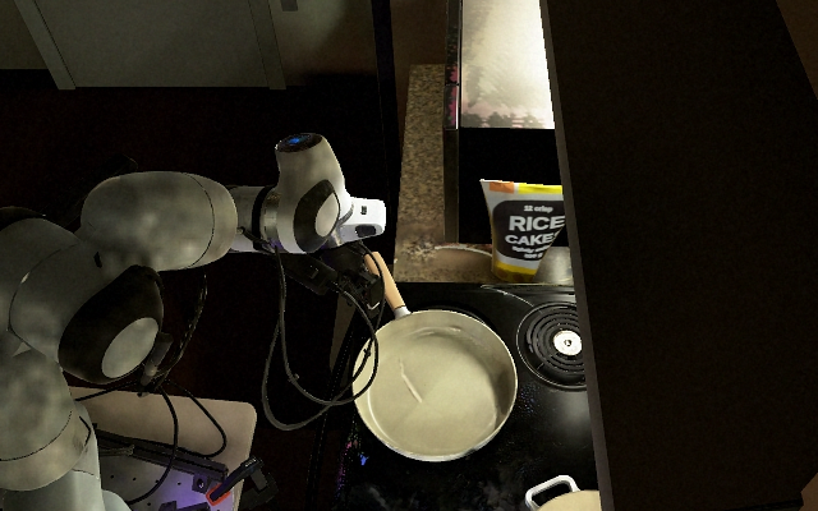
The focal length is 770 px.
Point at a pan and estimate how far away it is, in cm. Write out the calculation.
Location: (449, 405)
Edges: (373, 434), (456, 312)
Apparent span = √((456 - 373)² + (434 - 312)²) = 148 px
Real span ≈ 27.0 cm
Depth = focal length × real span / apparent span = 770 × 27.0 / 148 = 140.5 cm
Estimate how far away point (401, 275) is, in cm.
164.2
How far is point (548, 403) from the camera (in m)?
1.380
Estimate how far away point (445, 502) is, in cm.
127.6
